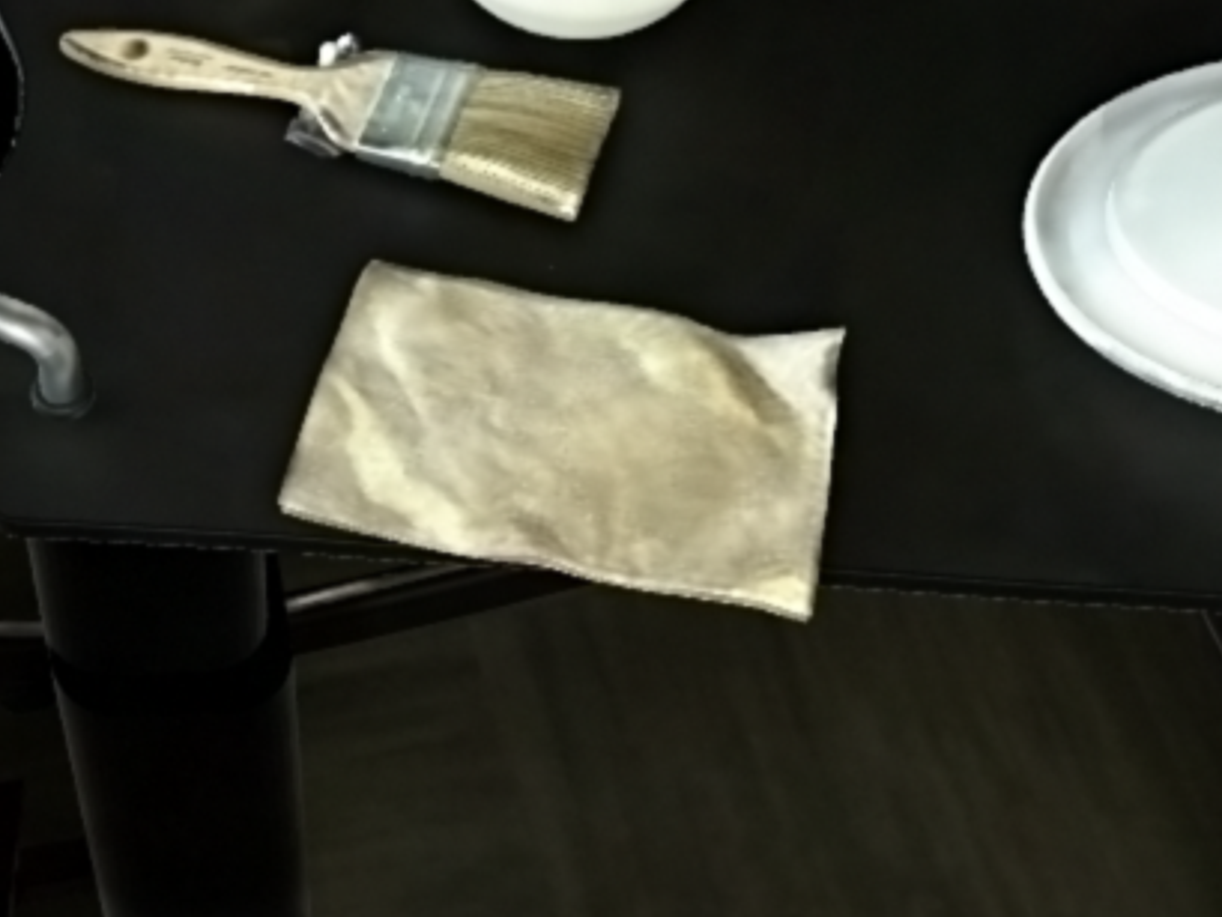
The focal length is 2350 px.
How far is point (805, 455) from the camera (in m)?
0.756
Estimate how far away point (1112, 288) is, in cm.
78.6
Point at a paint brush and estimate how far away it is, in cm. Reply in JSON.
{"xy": [428, 123], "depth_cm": 85.3}
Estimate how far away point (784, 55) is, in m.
0.893
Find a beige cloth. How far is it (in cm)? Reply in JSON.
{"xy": [467, 398], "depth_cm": 77.7}
